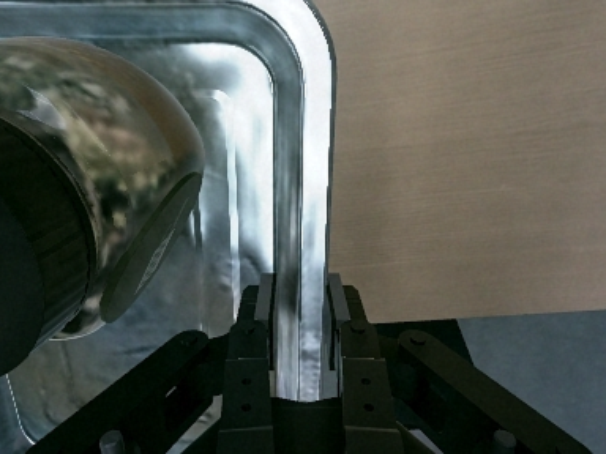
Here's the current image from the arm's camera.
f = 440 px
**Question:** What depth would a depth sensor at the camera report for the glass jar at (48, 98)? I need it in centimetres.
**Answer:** 10.1 centimetres

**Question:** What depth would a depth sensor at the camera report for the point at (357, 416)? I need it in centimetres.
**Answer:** 10.3 centimetres

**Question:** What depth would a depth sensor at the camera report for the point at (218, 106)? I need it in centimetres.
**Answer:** 16.5 centimetres

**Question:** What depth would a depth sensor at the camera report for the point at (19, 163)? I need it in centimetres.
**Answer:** 8.8 centimetres

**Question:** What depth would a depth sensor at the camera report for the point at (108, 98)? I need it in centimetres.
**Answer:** 10.9 centimetres

